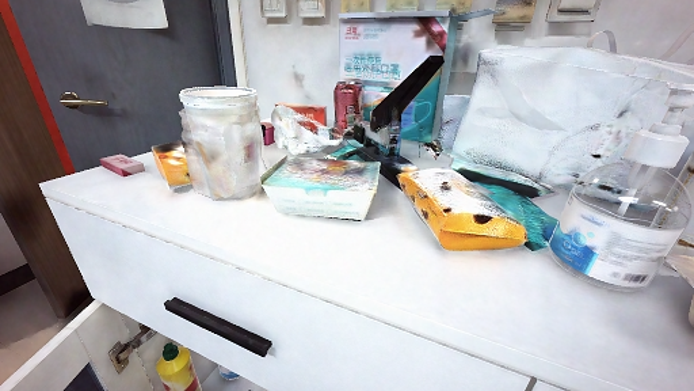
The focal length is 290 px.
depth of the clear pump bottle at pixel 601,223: 23.6 cm
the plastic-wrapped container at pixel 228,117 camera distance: 31.1 cm
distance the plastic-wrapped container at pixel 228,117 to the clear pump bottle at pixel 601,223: 36.0 cm
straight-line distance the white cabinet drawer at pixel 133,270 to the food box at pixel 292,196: 24.8 cm
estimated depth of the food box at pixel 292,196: 32.9 cm
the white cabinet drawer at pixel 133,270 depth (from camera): 38.3 cm
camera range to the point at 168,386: 60.6 cm
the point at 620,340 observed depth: 20.6 cm
